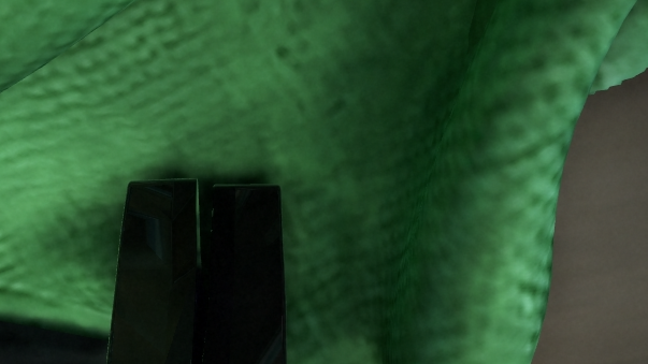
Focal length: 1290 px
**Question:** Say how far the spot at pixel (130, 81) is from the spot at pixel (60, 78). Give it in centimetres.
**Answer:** 0.7

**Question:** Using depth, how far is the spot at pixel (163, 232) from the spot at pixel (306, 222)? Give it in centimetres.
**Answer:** 1.9

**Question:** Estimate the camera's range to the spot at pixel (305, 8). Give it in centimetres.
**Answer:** 12.0

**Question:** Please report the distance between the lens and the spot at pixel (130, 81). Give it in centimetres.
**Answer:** 12.3

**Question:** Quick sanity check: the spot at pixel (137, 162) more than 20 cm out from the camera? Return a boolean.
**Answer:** False

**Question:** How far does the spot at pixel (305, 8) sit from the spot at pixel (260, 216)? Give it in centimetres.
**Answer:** 2.0

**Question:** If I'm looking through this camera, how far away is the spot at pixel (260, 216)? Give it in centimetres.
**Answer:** 12.3

